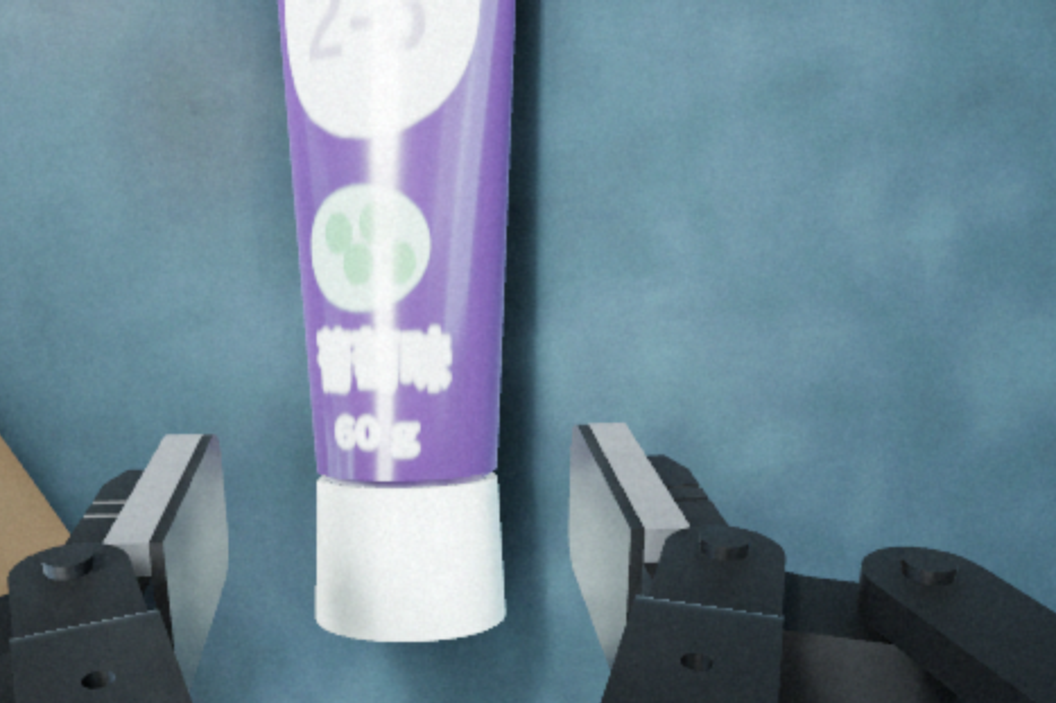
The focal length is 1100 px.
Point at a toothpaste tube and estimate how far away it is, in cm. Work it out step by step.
Position in the image: (381, 91)
Edges: (298, 244), (505, 244)
Size in the image = 505 - 298 = 207 px
True size: about 3.6 cm
Depth = focal length * true size / size in the image = 1100 * 3.6 / 207 = 19.1 cm
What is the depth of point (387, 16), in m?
0.182
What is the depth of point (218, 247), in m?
0.217
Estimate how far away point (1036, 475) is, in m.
0.188
